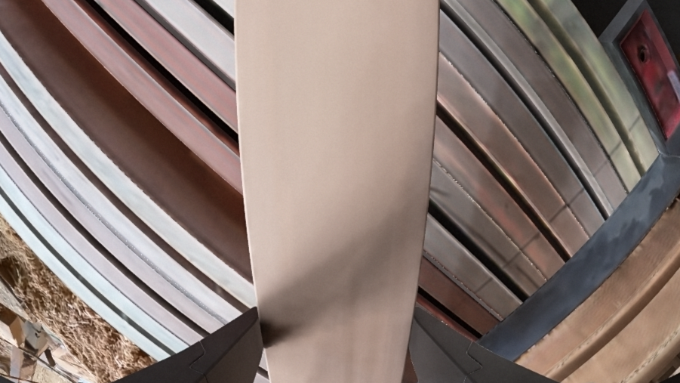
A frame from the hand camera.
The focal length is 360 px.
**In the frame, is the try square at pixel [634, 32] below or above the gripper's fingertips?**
Above

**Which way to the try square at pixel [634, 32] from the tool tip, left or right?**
Right

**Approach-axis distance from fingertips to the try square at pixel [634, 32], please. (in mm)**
Roughly 53 mm

